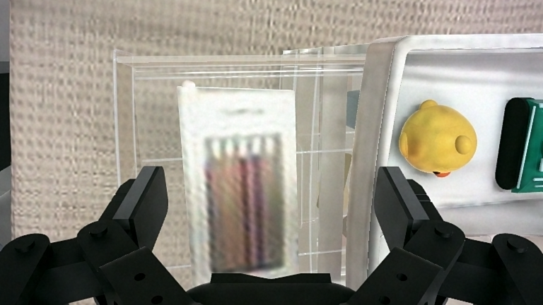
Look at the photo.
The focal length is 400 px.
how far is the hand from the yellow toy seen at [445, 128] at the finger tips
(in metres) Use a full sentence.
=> The yellow toy seen at [445, 128] sits 0.082 metres from the gripper's fingertips.
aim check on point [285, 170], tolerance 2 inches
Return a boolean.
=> True
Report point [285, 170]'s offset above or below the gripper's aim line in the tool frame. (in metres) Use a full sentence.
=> The up/down offset of point [285, 170] from the tool axis, in the tool frame, is 0.040 metres down.
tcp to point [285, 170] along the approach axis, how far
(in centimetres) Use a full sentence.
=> Along the tool axis, point [285, 170] sits beyond the tool tip by 7.6 centimetres.
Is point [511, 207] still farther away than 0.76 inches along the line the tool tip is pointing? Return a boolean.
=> True
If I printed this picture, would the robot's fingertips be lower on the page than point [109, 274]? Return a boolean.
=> False.
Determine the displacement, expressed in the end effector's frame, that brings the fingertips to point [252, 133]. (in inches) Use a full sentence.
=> The hand-frame displacement from the fingertips to point [252, 133] is 0.5 inches to the left, 0.6 inches down and 3.1 inches forward.
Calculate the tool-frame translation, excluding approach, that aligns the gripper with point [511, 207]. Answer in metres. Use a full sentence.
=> Aligning the claw with point [511, 207] in the gripper's frame takes 0.133 metres to the right and 0.042 metres down.
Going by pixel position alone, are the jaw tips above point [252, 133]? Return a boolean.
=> False.
